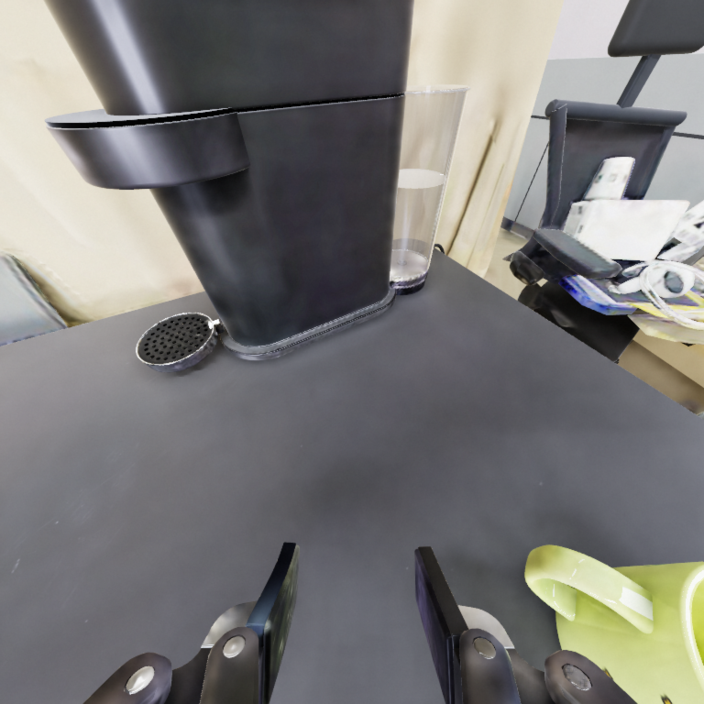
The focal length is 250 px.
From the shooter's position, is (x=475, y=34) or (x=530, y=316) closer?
(x=530, y=316)

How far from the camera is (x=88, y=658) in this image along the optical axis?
0.544 ft

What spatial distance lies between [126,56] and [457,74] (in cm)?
54.8

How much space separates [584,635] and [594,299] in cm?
89.3

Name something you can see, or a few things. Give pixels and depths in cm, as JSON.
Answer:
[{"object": "black round drip tray", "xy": [176, 349], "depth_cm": 30.1}]

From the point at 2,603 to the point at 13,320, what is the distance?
518 mm

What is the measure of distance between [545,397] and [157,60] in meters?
0.42

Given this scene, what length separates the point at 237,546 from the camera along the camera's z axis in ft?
0.66

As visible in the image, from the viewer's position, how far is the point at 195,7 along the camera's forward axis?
0.470 feet

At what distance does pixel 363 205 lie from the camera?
0.886ft

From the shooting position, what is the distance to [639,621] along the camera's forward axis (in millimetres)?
115

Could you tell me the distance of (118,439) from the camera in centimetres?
26.5

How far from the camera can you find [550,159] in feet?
2.34

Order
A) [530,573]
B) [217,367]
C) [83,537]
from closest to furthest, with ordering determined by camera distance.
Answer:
1. [530,573]
2. [83,537]
3. [217,367]

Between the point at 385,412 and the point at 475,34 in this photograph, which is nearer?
the point at 385,412

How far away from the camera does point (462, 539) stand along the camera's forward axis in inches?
7.91

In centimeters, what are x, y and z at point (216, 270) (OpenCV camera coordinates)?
(-13.1, -7.9, 24.7)

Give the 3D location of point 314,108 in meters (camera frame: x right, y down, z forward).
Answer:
(-0.029, -0.189, 0.198)
